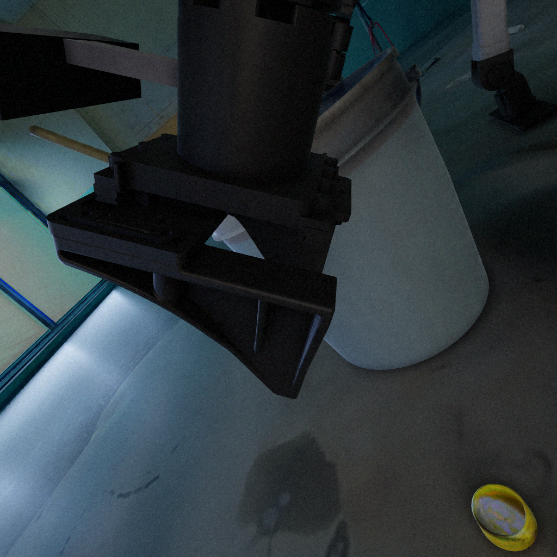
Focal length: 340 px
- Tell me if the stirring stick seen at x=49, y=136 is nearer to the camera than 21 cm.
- No.
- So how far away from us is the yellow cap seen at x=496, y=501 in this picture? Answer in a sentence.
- It's roughly 26.5 cm from the lens.
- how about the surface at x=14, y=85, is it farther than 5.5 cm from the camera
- Yes.
